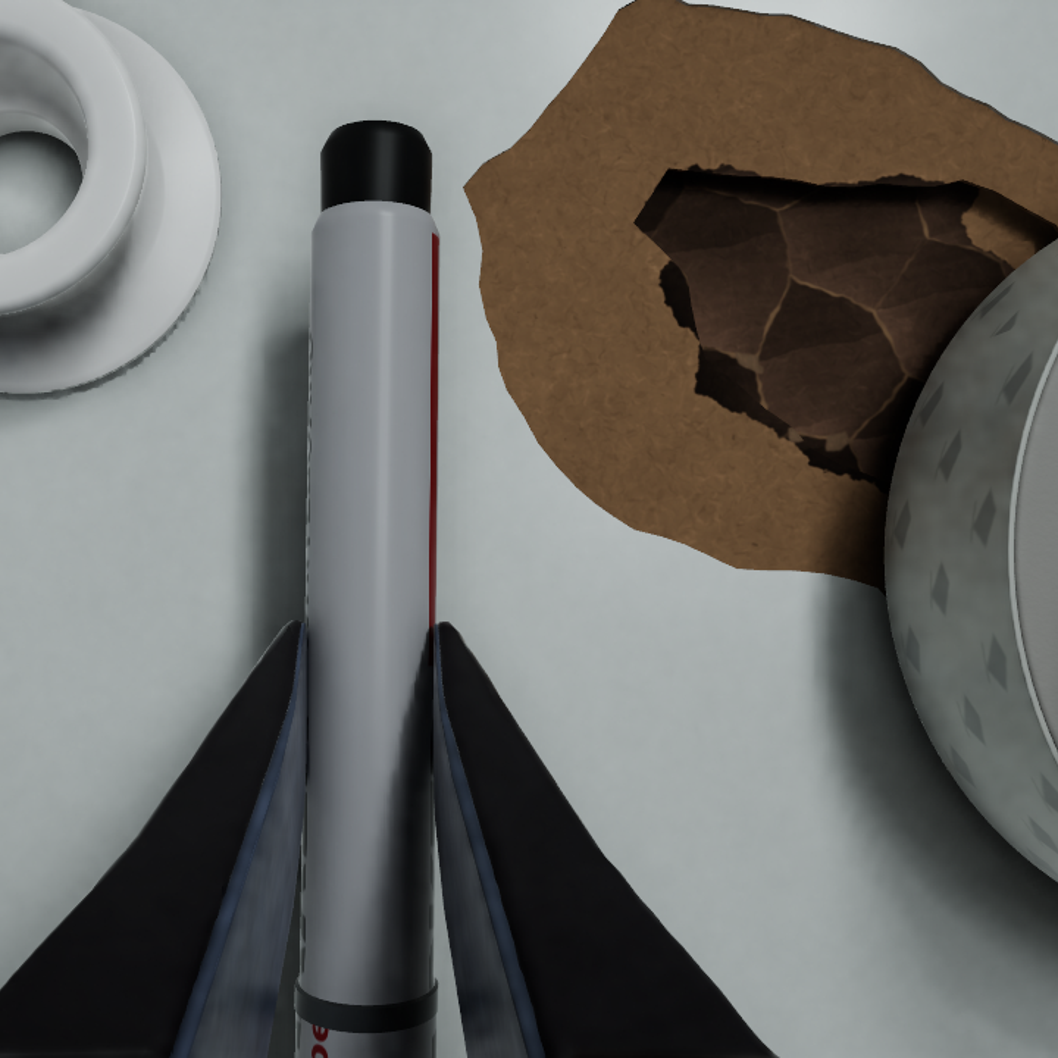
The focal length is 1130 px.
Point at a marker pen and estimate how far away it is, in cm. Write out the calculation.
Position in the image: (354, 927)
Edges: (306, 588), (437, 591)
Apparent size = √((437 - 306)² + (591 - 588)²) = 131 px
Actual size ≈ 1.5 cm
Distance = focal length × actual size / apparent size = 1130 × 1.5 / 131 = 12.9 cm
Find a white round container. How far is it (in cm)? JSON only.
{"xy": [80, 315], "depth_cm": 16.5}
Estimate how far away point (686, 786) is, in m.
0.17
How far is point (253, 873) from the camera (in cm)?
9.9
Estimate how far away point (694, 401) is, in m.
0.17
